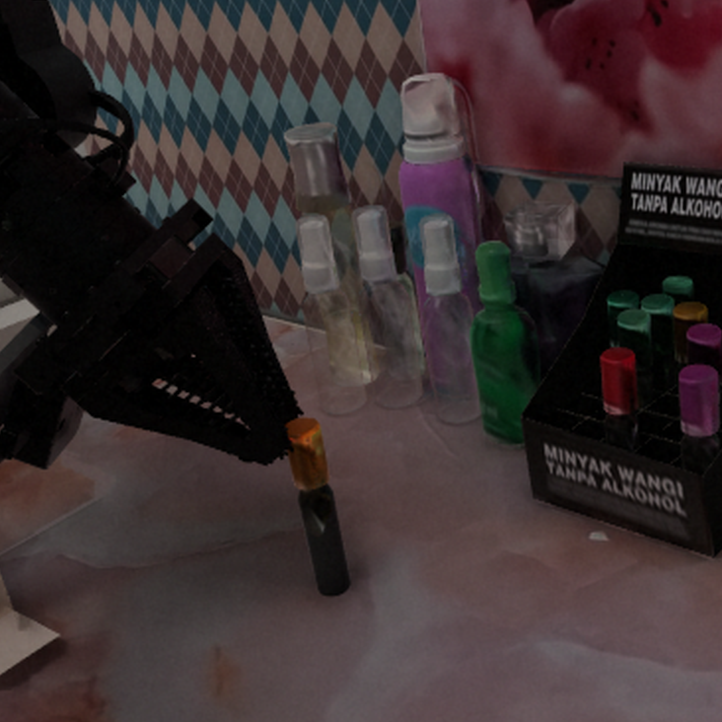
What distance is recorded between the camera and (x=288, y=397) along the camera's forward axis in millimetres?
491

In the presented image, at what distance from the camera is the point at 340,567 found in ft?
1.657

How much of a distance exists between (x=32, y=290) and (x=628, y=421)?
26.4cm

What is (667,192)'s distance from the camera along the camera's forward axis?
21.34 inches

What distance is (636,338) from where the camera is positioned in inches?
20.91

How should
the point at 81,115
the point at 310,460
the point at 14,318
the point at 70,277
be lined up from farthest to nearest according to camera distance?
the point at 14,318 → the point at 81,115 → the point at 310,460 → the point at 70,277

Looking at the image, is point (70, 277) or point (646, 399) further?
point (646, 399)

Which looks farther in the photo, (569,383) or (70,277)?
(569,383)

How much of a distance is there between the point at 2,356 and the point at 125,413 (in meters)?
0.056

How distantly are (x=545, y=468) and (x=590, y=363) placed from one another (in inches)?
2.71

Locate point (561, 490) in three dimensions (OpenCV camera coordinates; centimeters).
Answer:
(10.0, 6.4, 53.7)

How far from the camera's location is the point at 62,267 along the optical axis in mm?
437

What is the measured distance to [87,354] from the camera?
1.399 ft

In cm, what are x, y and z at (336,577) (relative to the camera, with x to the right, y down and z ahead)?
(-1.1, 10.0, 50.6)

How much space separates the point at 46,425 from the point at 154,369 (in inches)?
2.69

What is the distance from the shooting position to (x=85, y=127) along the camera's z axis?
1.386 feet

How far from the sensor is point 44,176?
43.5 cm
